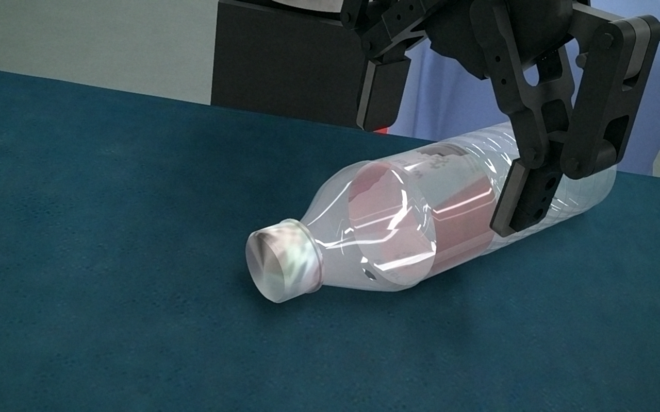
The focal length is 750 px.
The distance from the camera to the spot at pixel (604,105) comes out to 26.3 centimetres.
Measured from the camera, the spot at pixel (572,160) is 27.7 centimetres away.
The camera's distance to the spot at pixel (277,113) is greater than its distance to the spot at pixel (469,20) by 37.7 centimetres.
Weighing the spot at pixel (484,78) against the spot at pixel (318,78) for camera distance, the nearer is the spot at pixel (484,78).
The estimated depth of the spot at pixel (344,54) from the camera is 63.8 centimetres.
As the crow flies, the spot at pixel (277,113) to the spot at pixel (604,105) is 44.2 centimetres.
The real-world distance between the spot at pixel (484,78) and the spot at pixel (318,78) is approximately 35.9 centimetres.
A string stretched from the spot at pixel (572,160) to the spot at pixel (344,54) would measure 38.5 centimetres.
